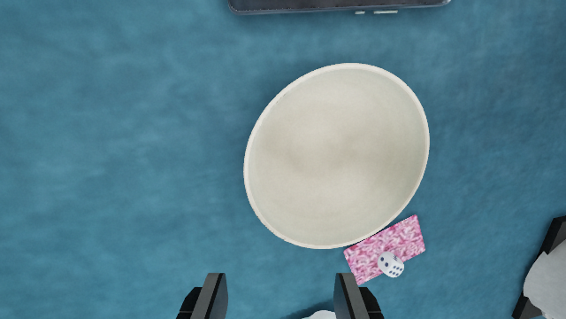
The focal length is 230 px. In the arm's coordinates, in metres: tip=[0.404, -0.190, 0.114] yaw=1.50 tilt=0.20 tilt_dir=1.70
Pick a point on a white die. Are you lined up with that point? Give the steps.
White die: at (390, 268)
Where the gripper would land: (259, 191)
Offset right in the image ≈ 0.123 m
Offset up in the image ≈ -0.086 m
Image right, in the arm's axes = (cos(yaw), sin(yaw)) = (cos(1.50), sin(1.50)) = (0.071, 0.997)
Image up, in the arm's axes = (-sin(yaw), cos(yaw)) = (-0.997, 0.071)
Move = offset right × image right + offset up × image up = 0.123 × (0.071, 0.997) + (-0.086) × (-0.997, 0.071) = (0.094, 0.117) m
New position = tip + move = (0.404, -0.190) + (0.094, 0.117) = (0.498, -0.073) m
Length of the move = √(0.094² + 0.117²) = 0.150 m
Lined up (within 0.02 m)? 0.150 ≥ 0.02, so no
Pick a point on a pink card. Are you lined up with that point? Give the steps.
Pink card: at (405, 247)
Where the gripper would land: (259, 191)
Offset right in the image ≈ 0.153 m
Offset up in the image ≈ -0.081 m
Image right, in the arm's axes = (cos(yaw), sin(yaw)) = (cos(1.50), sin(1.50)) = (0.071, 0.997)
Image up, in the arm's axes = (-sin(yaw), cos(yaw)) = (-0.997, 0.071)
Move = offset right × image right + offset up × image up = 0.153 × (0.071, 0.997) + (-0.081) × (-0.997, 0.071) = (0.092, 0.147) m
New position = tip + move = (0.404, -0.190) + (0.092, 0.147) = (0.496, -0.043) m
Length of the move = √(0.092² + 0.147²) = 0.173 m
Lined up (within 0.02 m)? 0.173 ≥ 0.02, so no
